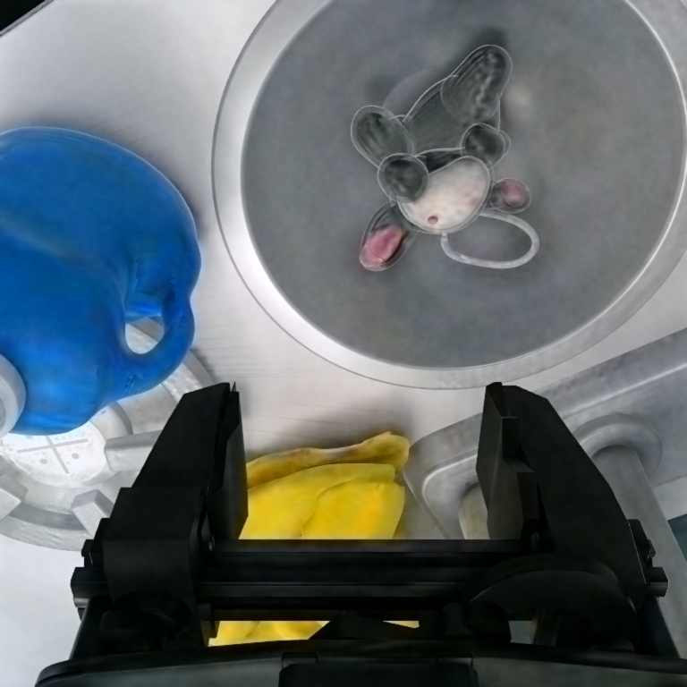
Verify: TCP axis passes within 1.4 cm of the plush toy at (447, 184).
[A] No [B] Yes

[A]

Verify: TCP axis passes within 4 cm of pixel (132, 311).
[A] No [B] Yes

[A]

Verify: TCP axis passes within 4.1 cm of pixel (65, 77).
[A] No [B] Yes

[A]

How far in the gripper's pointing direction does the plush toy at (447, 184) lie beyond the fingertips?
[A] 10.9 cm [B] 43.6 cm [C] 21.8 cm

[A]

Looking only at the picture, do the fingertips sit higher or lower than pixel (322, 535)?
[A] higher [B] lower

[A]

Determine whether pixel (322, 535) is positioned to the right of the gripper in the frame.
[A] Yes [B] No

[B]

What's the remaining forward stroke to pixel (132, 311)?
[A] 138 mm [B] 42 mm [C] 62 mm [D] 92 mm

[C]

